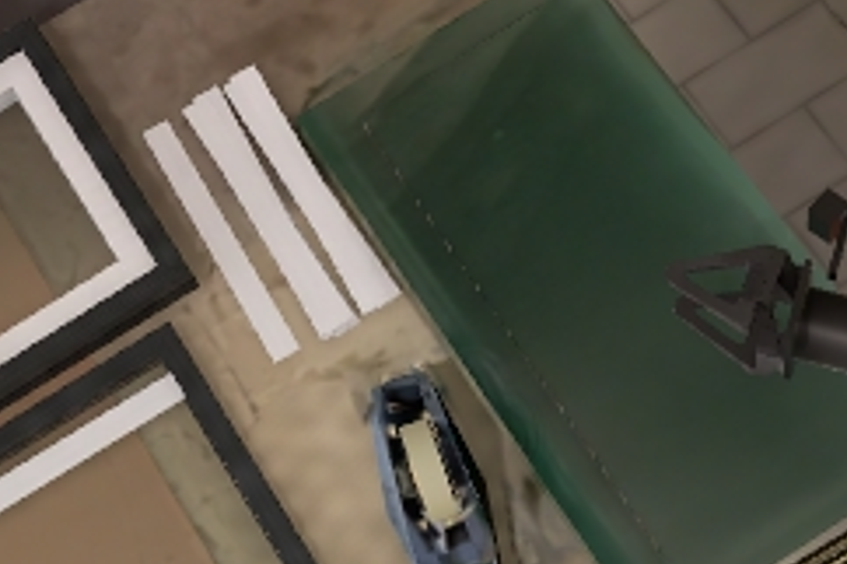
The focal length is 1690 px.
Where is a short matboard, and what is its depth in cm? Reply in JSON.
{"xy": [323, 215], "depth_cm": 160.0}
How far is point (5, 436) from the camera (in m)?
1.561
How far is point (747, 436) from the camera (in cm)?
143.3
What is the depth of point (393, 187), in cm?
156.3
